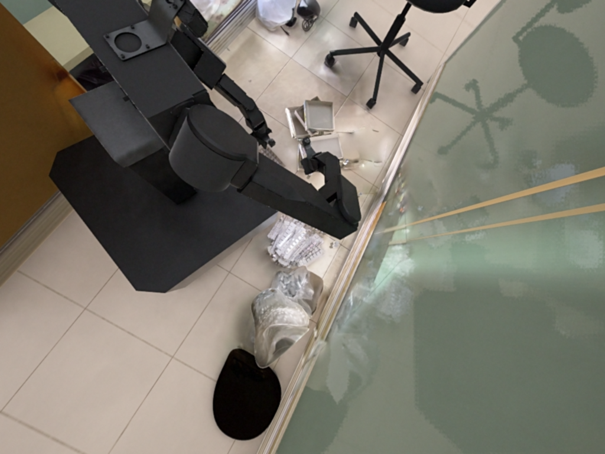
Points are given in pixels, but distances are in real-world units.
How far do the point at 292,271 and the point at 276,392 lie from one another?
496 millimetres

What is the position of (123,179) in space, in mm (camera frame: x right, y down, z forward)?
(-629, -167, 761)

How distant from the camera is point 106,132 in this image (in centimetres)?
44.0

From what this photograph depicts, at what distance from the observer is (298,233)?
104.1 centimetres

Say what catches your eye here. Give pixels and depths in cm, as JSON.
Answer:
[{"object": "tray", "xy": [316, 122], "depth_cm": 110.6}, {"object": "office chair", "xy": [391, 35], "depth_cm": 119.6}]

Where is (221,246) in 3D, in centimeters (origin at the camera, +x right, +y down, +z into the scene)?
(-29.4, 7.2, 78.6)

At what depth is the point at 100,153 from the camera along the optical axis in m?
0.761

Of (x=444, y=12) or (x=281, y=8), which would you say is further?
(x=281, y=8)

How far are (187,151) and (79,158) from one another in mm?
701

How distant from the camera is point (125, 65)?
1.164 feet

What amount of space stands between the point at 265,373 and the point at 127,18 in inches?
44.41

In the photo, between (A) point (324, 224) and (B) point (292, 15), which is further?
(B) point (292, 15)

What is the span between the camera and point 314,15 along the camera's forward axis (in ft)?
4.406

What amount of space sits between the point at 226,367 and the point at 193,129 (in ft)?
3.112

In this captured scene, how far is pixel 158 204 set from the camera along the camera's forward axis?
769 mm

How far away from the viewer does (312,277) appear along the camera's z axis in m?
0.974

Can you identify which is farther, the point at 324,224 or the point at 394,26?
the point at 394,26

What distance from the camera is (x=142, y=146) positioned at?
1.491 feet
